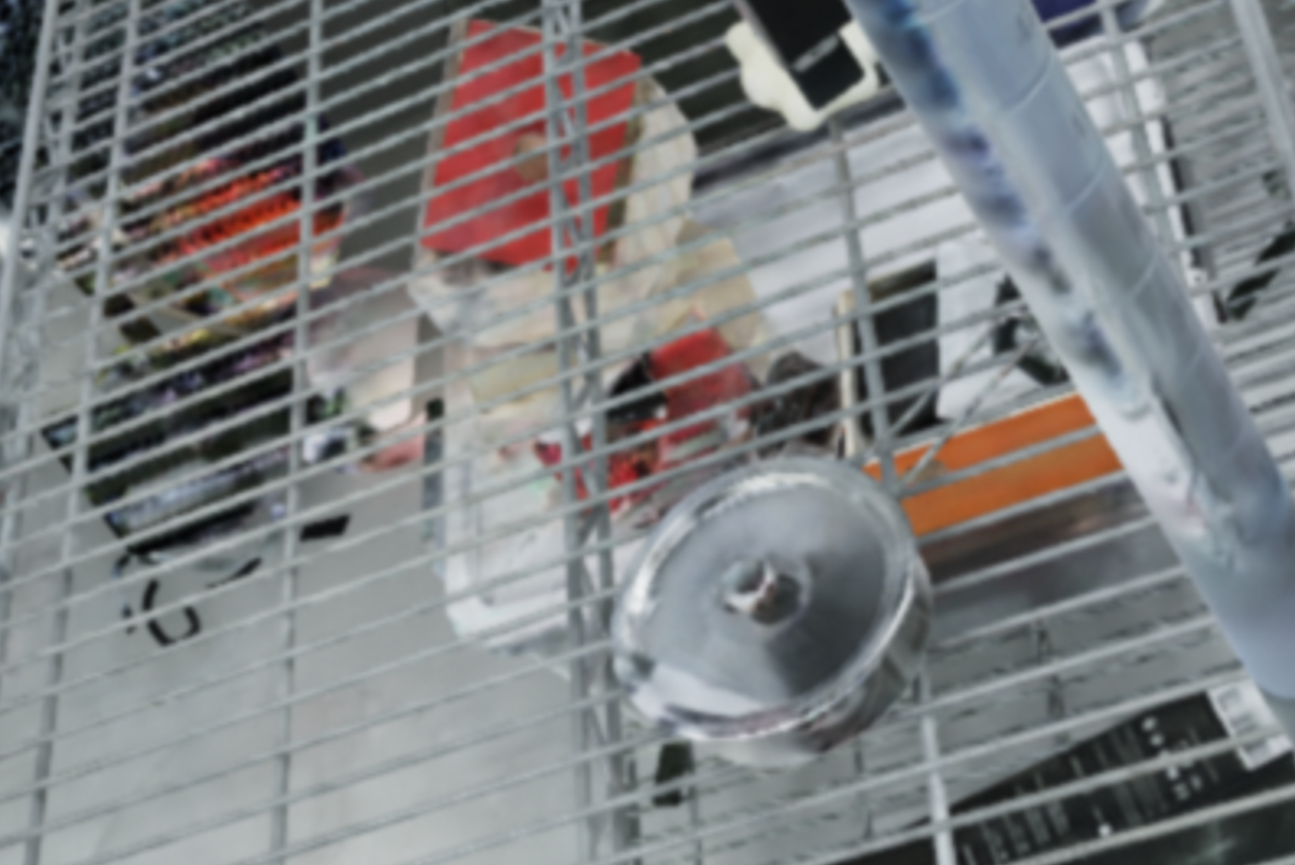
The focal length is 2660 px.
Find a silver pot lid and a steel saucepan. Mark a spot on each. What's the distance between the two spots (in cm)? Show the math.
Silver pot lid: at (709, 651), depth ≈ 79.8 cm
Steel saucepan: at (839, 723), depth ≈ 77.7 cm
Offset in the image plane ≈ 4.1 cm
Depth offset = 79.8 - 77.7 = 2.1 cm
Straight-line distance = √(offset in the image plane² + depth offset²) = √(4.1² + 2.1²) = 4.6 cm
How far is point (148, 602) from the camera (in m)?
2.074
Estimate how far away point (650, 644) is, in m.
0.813
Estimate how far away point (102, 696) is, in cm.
206.3
